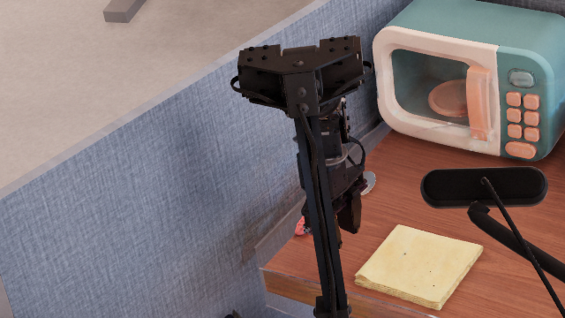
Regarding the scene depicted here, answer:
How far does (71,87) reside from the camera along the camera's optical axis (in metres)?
3.328

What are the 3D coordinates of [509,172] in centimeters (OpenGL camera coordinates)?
(16.6, -1.0, -97.1)

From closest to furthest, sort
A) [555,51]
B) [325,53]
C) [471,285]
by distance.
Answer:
1. [325,53]
2. [471,285]
3. [555,51]

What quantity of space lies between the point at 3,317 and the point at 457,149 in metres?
0.590

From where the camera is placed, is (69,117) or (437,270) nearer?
(437,270)

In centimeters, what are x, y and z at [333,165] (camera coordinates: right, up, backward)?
(5.2, -0.7, -137.5)

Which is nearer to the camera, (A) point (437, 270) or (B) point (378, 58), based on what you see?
(A) point (437, 270)

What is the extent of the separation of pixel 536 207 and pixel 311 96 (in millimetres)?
547

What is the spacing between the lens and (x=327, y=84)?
1.078m

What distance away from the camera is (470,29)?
1.567 m

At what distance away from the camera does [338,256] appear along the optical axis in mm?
1119

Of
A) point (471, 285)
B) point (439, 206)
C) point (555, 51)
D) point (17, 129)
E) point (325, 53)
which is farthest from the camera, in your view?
point (17, 129)

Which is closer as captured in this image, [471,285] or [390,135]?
[471,285]

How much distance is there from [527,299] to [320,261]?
0.360m

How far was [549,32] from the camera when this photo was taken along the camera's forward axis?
1.541 metres

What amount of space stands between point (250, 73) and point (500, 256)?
0.496 m

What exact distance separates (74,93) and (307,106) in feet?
7.579

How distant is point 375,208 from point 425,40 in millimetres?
206

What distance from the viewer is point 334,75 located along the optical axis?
1075 mm

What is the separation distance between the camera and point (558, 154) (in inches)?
62.93

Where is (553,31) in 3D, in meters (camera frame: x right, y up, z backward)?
(0.314, 0.148, -1.544)

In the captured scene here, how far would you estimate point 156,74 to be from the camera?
3321mm

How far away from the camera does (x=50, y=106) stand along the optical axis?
3263 mm
